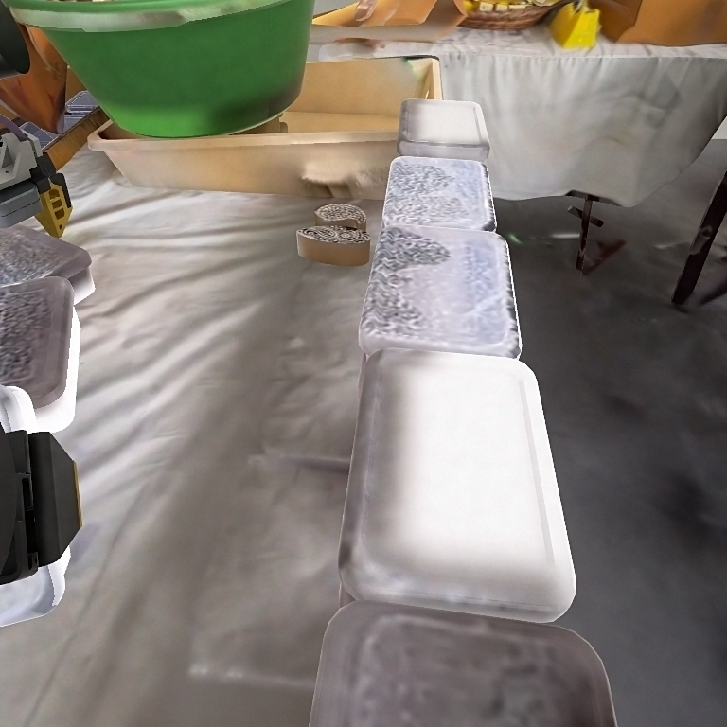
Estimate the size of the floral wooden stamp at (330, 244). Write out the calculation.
Actual span ≈ 8.4 cm
Endpoints: (297, 242), (369, 248)
Span in the image = √((369 − 297)² + (248 − 242)²) = 72 px
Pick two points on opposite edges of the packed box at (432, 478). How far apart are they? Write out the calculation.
Actual span ≈ 9.0 cm
Endpoints: (350, 468), (559, 494)
Span in the image = √((559 − 350)² + (494 − 468)²) = 211 px
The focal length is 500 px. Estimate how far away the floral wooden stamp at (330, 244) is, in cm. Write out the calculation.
Distance from the camera = focal length × actual span / span in the image = 500 × 8.4 / 72 = 58.3 cm
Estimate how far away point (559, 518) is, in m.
0.21
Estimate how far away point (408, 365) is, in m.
0.27
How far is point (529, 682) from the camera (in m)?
0.17
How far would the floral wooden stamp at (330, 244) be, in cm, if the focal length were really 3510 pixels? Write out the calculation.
Distance from the camera = focal length × actual span / span in the image = 3510 × 8.4 / 72 = 409.5 cm
